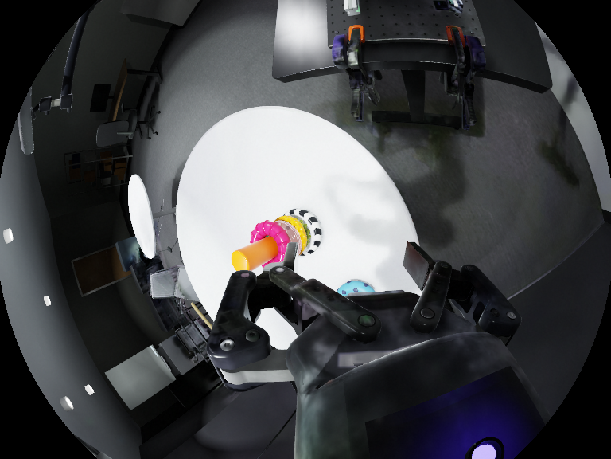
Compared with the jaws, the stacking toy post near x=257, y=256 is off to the left.
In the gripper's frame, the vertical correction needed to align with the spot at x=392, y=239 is 0.076 meters down.
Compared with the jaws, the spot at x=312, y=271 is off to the left.
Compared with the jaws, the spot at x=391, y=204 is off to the right.
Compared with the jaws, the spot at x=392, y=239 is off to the right.
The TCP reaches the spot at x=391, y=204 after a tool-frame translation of 0.115 meters right, 0.011 meters down and 0.202 meters forward.
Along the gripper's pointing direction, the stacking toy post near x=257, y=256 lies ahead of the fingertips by 0.130 meters.
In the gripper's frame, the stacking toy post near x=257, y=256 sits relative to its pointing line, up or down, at 0.078 meters down.
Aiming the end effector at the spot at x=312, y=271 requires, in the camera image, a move down.
